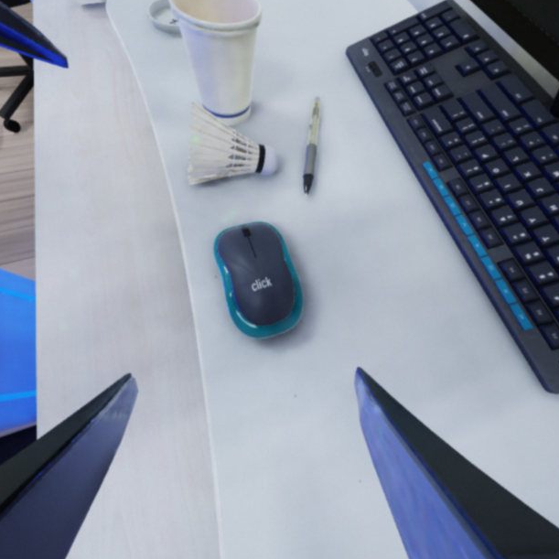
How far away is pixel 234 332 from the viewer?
0.189m

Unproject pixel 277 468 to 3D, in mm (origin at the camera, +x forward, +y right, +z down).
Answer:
(166, -2, 121)

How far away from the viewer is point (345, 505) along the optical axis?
16.4cm

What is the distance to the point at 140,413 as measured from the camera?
0.703 ft

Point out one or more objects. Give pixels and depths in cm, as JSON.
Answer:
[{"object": "white paper cup", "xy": [220, 13], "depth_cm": 20.5}, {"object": "white badminton shuttlecock", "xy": [205, 153], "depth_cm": 18.6}]

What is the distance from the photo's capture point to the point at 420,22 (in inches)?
11.30

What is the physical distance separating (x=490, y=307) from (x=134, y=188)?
38.8 cm

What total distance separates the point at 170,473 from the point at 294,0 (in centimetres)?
61.0

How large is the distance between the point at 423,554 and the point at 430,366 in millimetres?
156

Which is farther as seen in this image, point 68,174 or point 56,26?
point 56,26

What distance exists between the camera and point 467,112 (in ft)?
0.822

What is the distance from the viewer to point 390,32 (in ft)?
0.952

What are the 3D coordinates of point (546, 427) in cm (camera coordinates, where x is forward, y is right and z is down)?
(19.2, 19.9, 10.8)

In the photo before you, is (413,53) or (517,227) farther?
(413,53)

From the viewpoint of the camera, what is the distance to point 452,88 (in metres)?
0.260

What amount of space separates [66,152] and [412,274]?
1.375ft

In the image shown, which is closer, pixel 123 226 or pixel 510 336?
pixel 510 336

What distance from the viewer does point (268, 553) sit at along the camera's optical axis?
15.3 centimetres
